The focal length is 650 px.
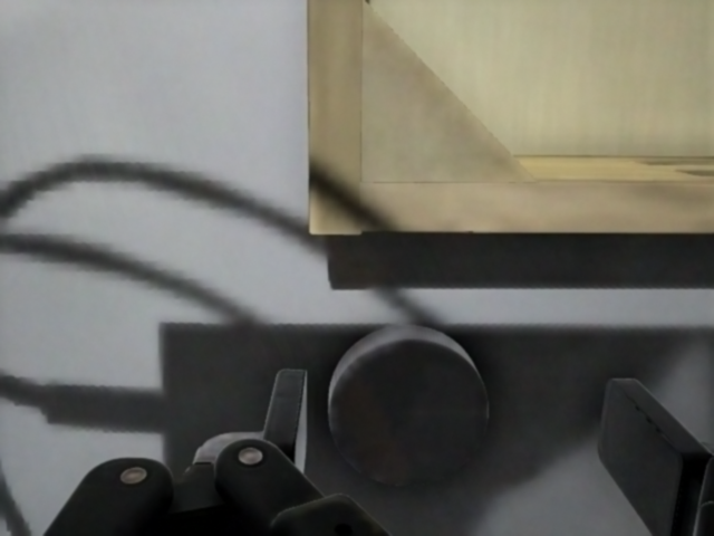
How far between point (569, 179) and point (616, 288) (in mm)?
71

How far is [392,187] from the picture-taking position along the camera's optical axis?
0.349 ft

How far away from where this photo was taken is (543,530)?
0.611 feet

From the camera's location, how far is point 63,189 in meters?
0.16

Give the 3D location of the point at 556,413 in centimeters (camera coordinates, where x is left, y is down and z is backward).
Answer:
(-5.4, 3.9, -17.7)

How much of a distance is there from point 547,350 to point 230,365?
8.3cm

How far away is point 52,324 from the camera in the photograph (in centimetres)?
16.7

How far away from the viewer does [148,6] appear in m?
0.15

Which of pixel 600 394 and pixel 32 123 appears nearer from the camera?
pixel 32 123

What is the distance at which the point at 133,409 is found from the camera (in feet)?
0.57

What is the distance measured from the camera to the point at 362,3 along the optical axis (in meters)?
0.10

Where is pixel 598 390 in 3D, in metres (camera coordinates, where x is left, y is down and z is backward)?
(-0.065, 0.033, -0.176)

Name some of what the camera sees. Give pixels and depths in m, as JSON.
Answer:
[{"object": "bottle cap", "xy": [402, 407], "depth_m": 0.163}]

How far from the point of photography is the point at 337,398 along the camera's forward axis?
0.532 feet

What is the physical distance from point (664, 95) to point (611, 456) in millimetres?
86

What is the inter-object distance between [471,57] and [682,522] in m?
0.11

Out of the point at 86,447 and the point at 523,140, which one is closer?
the point at 523,140

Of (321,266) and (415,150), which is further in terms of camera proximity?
(321,266)
